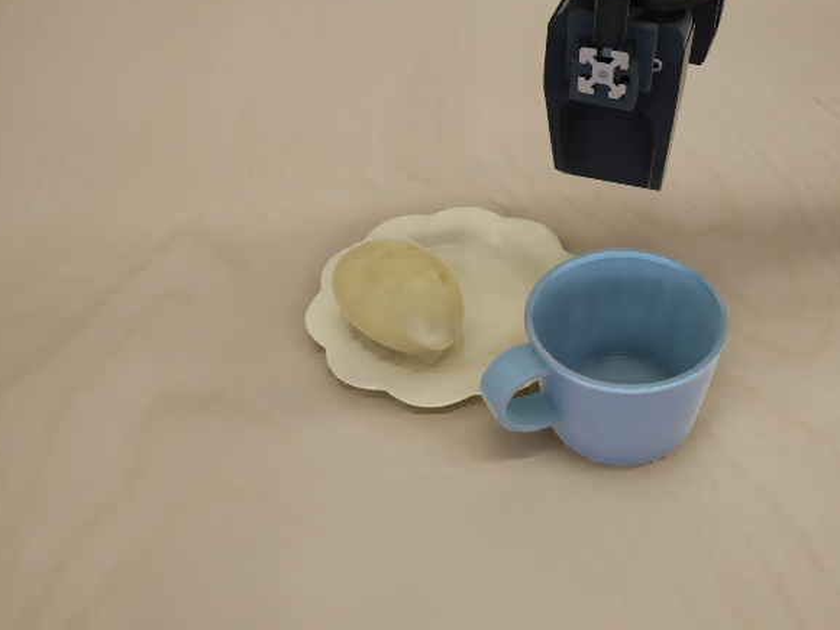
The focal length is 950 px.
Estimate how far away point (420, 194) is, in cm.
38.1
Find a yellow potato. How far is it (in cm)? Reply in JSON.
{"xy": [426, 315], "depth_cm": 29.1}
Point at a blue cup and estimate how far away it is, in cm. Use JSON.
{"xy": [600, 377], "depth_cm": 30.5}
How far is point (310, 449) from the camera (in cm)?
28.8
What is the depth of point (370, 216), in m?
0.372
